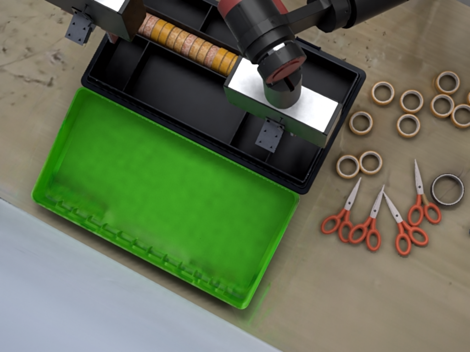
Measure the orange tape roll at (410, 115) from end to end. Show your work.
Real span ≈ 3.5 cm
Edge pixels: (408, 114), (408, 137)
Span in pixels = 137 − 114 = 23 px
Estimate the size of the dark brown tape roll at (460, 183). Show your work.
Real span ≈ 5.0 cm
Edge pixels: (431, 197), (462, 182)
Span in pixels = √((462 − 431)² + (197 − 182)²) = 34 px
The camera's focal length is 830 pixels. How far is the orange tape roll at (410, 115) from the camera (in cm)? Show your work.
Depth = focal length × real span / span in pixels = 830 × 3.5 / 23 = 126.3 cm
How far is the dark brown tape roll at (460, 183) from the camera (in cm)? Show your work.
Depth = focal length × real span / span in pixels = 830 × 5.0 / 34 = 122.1 cm
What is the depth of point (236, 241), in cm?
124.7
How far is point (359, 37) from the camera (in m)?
1.295
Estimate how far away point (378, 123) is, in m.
1.276
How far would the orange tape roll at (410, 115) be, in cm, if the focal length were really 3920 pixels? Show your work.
Depth = focal length × real span / span in pixels = 3920 × 3.5 / 23 = 596.5 cm
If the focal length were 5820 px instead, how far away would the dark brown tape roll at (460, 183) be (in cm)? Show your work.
Depth = focal length × real span / span in pixels = 5820 × 5.0 / 34 = 855.9 cm
